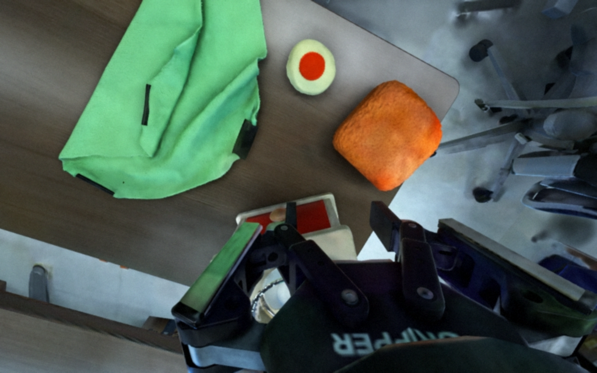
1. Need depth of the green cloth at pixel (150, 130) from the camera. Measure in millimetres.
265 millimeters.
2. Are the camera and the spot at (243, 45) separated by more than 600 millimeters? Reply YES or NO.
NO.
3. Now determine: the spot at (127, 220) or the spot at (480, 25), which is farther from the camera?
The spot at (480, 25).
4. I'd like the distance from the camera to the yellow plush at pixel (315, 72). Measure in millimetres.
230 millimeters.
5. The spot at (529, 141) or the spot at (447, 200): which one is farther away from the camera?
The spot at (447, 200).
6. Which of the spot at (459, 4) and the spot at (253, 254) is at the greater distance from the camera?
The spot at (459, 4).
